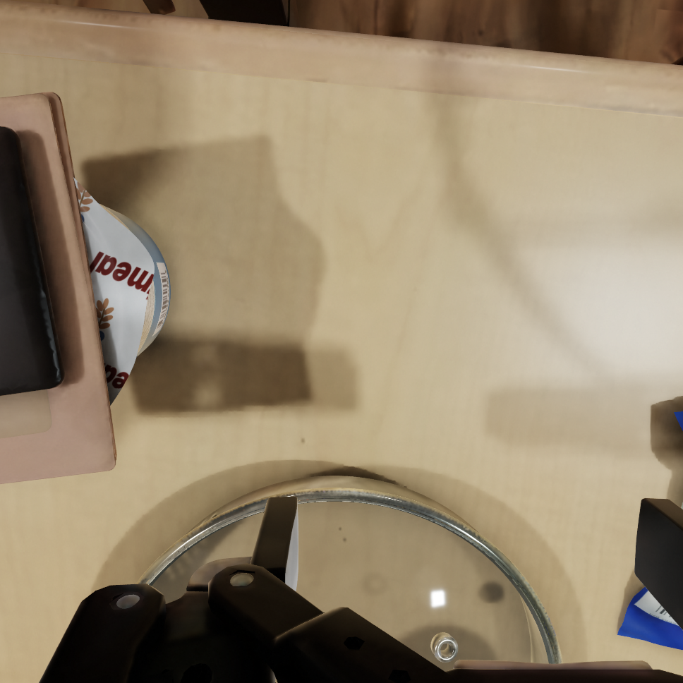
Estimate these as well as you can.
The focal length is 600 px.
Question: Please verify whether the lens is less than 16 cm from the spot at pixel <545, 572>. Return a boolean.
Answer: false

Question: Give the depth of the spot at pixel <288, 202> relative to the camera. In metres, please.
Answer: 0.262 m

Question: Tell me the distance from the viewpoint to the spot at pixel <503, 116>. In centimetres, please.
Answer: 25.8 cm

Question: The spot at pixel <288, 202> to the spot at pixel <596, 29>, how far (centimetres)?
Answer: 95.8 cm

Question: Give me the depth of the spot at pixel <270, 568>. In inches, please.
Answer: 4.5 in

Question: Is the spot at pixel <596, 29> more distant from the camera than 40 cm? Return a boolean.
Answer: true

